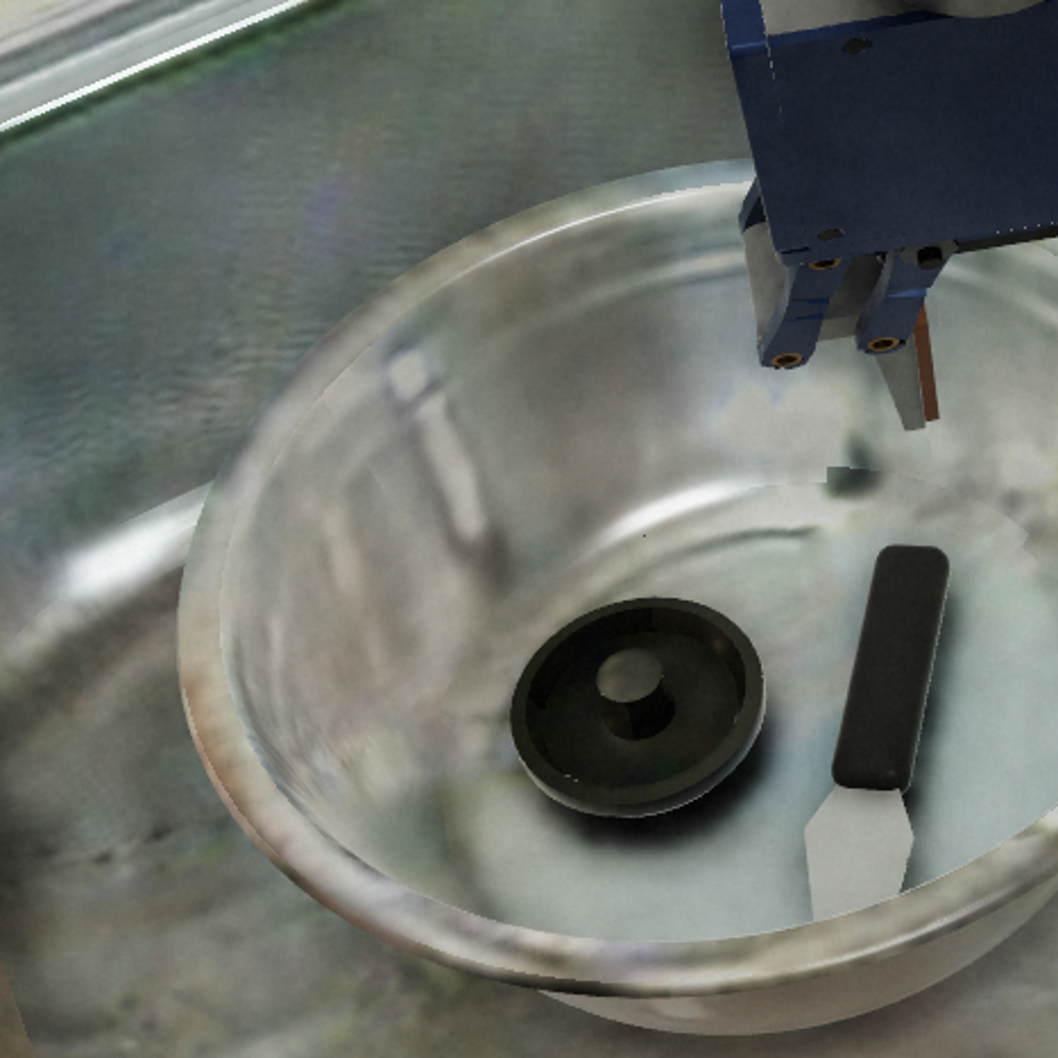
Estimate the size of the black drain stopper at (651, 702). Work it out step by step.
Physical span ≈ 6.2 cm
Opposite edges: (516, 748), (761, 666)
Span in pixels = √((761 - 516)² + (748 - 666)²) = 258 px
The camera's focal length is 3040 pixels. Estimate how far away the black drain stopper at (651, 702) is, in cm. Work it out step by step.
Depth = focal length · physical span / span in pixels = 3040 · 6.2 / 258 = 73.1 cm
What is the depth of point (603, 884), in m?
0.71
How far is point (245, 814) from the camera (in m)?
0.64
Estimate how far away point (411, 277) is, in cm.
75.0
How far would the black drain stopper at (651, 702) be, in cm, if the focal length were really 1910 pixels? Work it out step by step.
Depth = focal length · physical span / span in pixels = 1910 · 6.2 / 258 = 45.9 cm
